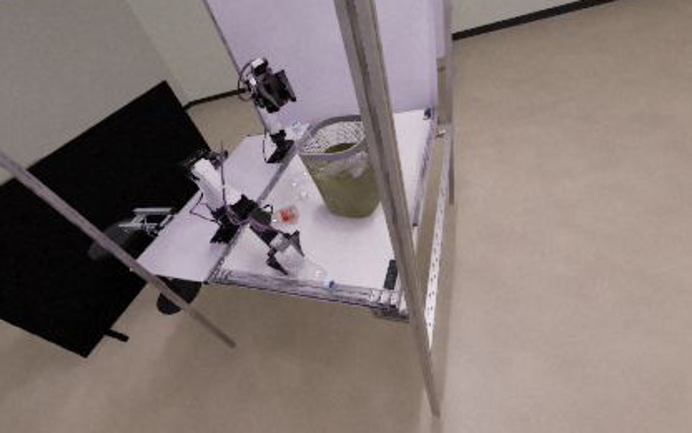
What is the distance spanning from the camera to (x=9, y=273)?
1466mm

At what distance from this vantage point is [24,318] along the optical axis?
1.523m

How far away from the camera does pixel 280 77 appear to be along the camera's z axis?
0.949 meters

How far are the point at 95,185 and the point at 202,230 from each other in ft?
4.153

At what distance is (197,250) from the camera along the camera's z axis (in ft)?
3.999

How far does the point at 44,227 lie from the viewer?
161.4cm

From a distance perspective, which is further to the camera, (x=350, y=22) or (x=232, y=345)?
(x=232, y=345)

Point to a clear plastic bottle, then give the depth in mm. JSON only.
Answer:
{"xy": [313, 273], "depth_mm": 886}

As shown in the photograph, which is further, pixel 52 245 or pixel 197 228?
pixel 52 245

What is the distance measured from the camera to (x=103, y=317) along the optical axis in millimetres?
1924

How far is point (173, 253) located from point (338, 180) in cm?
87.0

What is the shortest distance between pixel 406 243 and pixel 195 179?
0.815 metres

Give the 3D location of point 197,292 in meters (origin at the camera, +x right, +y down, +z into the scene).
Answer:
(-1.144, 0.581, 2.075)

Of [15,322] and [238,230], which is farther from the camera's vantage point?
[15,322]

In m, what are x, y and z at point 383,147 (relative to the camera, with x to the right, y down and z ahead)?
(0.046, -0.087, 0.368)

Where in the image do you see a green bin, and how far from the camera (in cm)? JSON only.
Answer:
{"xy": [350, 205], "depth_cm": 105.6}

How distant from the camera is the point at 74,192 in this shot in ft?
5.775

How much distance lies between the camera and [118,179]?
2024mm

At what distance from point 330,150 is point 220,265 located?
0.655m
